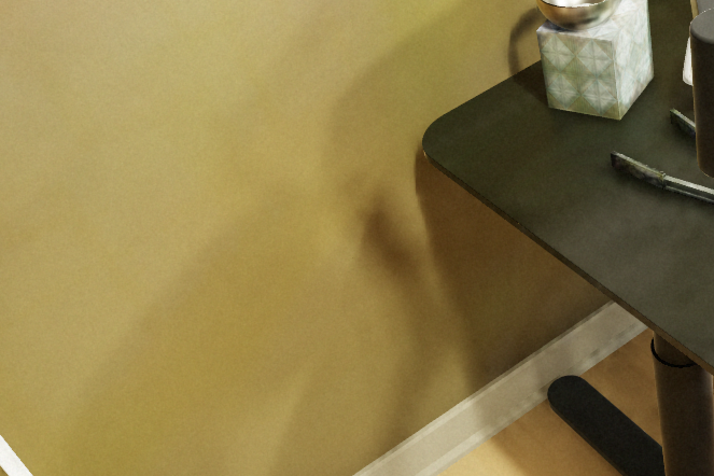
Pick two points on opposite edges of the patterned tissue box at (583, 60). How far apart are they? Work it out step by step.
Real size ≈ 16.1 cm
Edges: (541, 64), (652, 55)
Size in pixels = √((652 − 541)² + (64 − 55)²) = 111 px
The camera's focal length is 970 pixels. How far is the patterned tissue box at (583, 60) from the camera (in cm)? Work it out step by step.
Depth = focal length × real size ÷ size in pixels = 970 × 16.1 ÷ 111 = 140.7 cm
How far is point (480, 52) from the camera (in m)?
1.458
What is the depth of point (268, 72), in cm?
128.0
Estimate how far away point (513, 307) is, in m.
1.759
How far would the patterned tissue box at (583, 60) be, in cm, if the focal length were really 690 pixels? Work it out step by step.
Depth = focal length × real size ÷ size in pixels = 690 × 16.1 ÷ 111 = 100.1 cm
